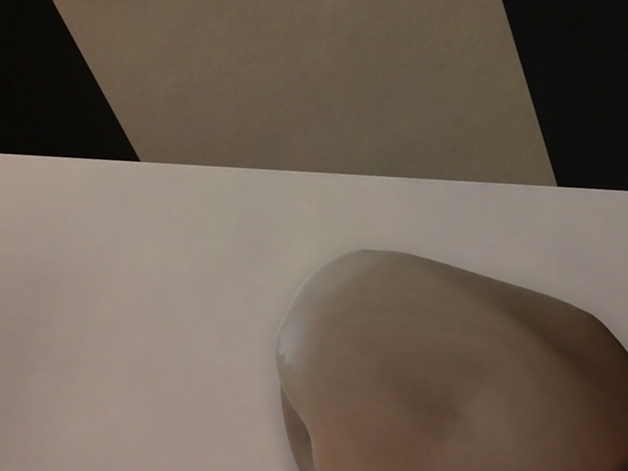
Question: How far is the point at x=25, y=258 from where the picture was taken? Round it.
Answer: Roughly 102cm

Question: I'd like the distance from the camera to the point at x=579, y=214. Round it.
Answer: Roughly 98cm

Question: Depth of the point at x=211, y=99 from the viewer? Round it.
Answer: Roughly 199cm

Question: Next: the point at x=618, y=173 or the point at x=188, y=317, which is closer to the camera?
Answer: The point at x=188, y=317

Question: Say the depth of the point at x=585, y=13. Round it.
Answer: Roughly 133cm

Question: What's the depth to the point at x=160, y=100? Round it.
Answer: Roughly 200cm

